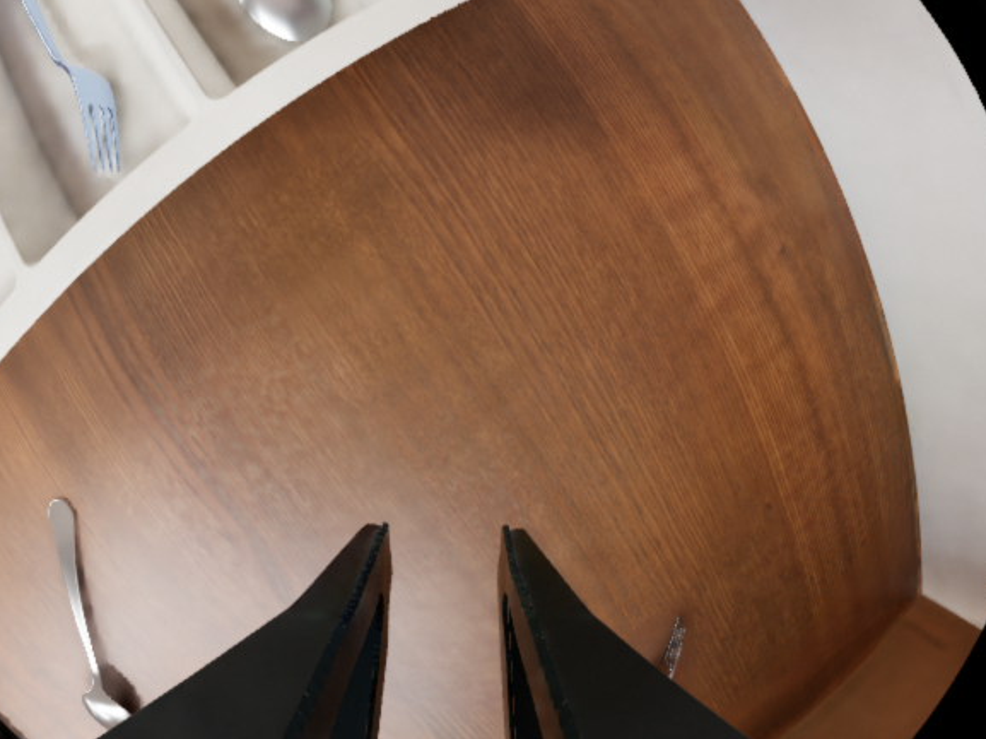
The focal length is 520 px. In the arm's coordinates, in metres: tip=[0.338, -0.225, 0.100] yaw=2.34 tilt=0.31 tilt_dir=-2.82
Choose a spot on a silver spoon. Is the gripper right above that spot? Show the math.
Silver spoon: at (108, 715)
Where the gripper would land: (407, 400)
Offset right in the image ~ -0.198 m
Offset up in the image ~ -0.201 m
Image right, in the arm's axes = (cos(yaw), sin(yaw)) = (cos(2.34), sin(2.34)) = (-0.696, 0.718)
Image up, in the arm's axes = (-sin(yaw), cos(yaw)) = (-0.718, -0.696)
Move = offset right * image right + offset up * image up = -0.198 * (-0.696, 0.718) + (-0.201) * (-0.718, -0.696) = (0.282, -0.002) m
New position = tip + move = (0.338, -0.225) + (0.282, -0.002) = (0.620, -0.227) m
Length of the move = sqrt(0.282**2 + (-0.002)**2) = 0.282 m
Lined up (within 0.02 m)? 0.282 >= 0.02, so no
